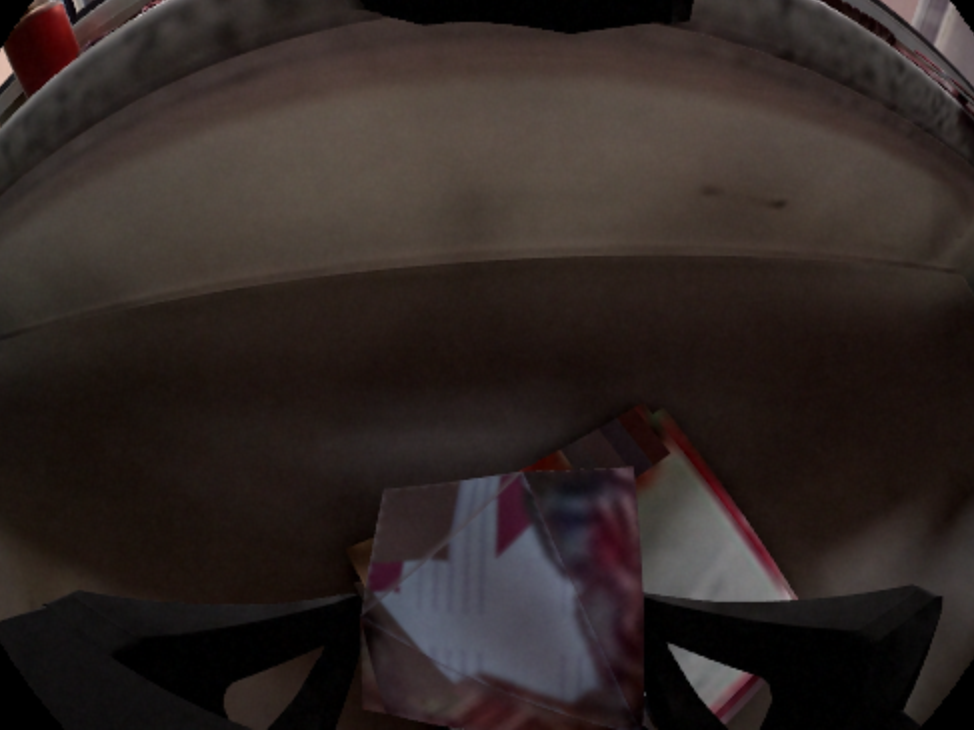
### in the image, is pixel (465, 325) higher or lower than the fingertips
In the image, pixel (465, 325) appears higher than the fingertips.

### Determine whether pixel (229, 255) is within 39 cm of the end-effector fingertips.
Yes.

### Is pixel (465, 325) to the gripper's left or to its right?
Easy: left.

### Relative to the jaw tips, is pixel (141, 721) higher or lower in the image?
Pixel (141, 721) is lower in the image.

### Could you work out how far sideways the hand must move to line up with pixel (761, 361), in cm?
About 14.7 cm right.

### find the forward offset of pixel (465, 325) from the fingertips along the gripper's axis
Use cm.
9.9 cm forward.

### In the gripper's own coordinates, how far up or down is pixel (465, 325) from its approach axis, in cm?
The gripper should go 9.5 cm up.

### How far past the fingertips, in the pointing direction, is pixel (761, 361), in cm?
8.8 cm forward.

